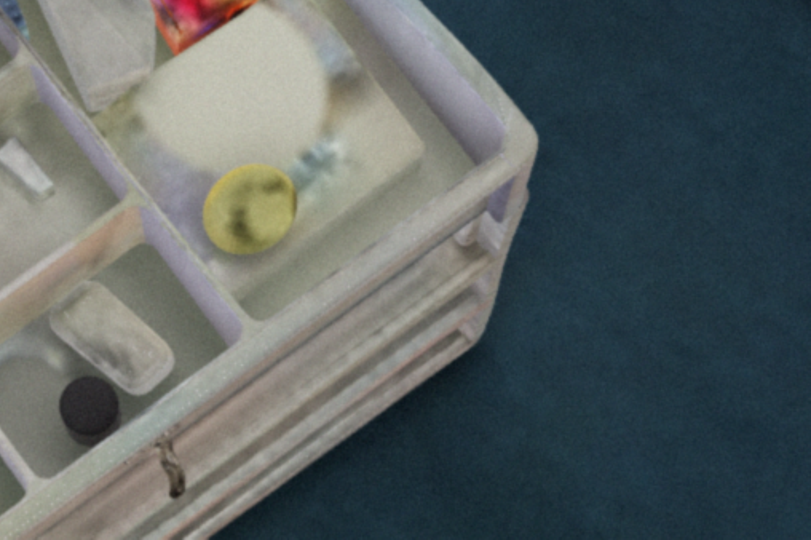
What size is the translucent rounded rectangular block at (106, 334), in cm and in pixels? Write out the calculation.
True size ≈ 3.2 cm
Opposite edges: (65, 297), (159, 381)
Size in pixels = √((159 - 65)² + (381 - 297)²) = 126 px
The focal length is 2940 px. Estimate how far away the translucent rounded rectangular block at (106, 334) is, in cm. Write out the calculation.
Distance from the camera = focal length · true size / size in pixels = 2940 · 3.2 / 126 = 74.7 cm
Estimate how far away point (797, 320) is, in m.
0.949
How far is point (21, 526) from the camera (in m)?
0.698
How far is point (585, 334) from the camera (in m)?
0.949
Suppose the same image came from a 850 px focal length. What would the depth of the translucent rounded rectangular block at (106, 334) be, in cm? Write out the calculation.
Distance from the camera = focal length · true size / size in pixels = 850 · 3.2 / 126 = 21.6 cm
